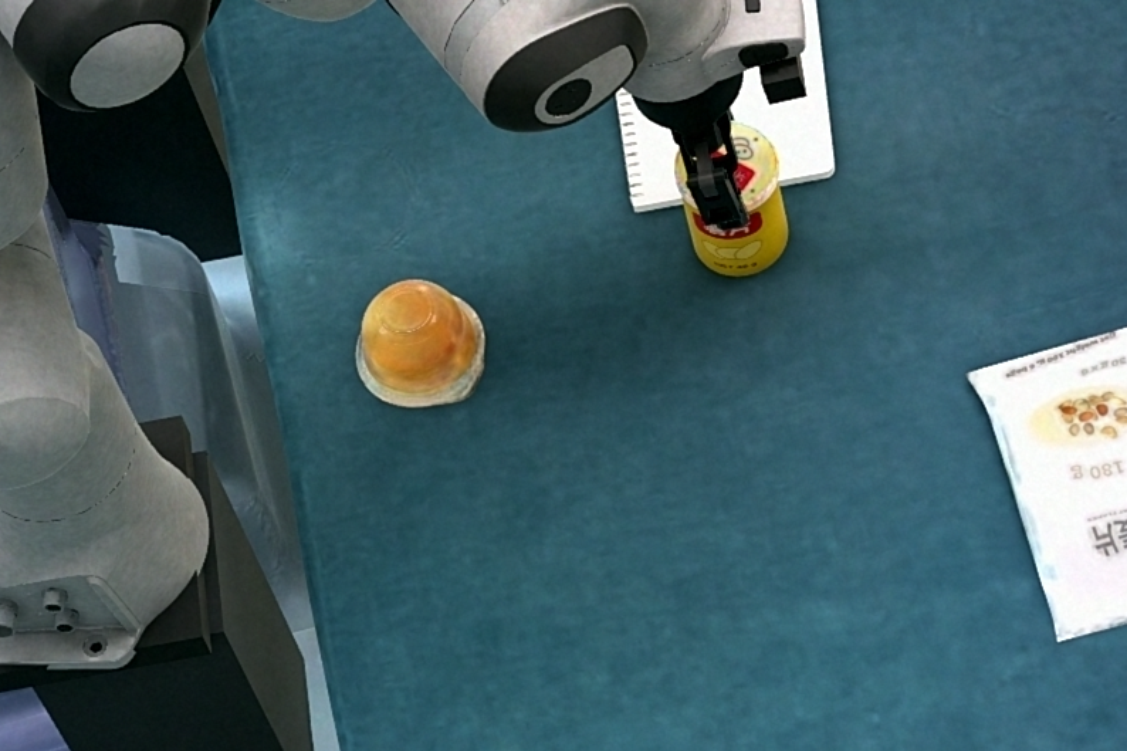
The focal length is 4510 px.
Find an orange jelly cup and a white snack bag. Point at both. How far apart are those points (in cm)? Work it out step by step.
Orange jelly cup: pixel (418, 334), depth: about 304.5 cm
White snack bag: pixel (1062, 430), depth: about 296.9 cm
Offset across the image: about 43.0 cm
Depth offset = 304.5 - 296.9 = 7.6 cm
Total distance = sqrt(offset across the image^2 + depth offset^2) = sqrt(43.0^2 + 7.6^2) = 43.7 cm
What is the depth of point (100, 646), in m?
3.000
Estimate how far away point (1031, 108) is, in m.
3.108
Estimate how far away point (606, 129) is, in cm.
315.8
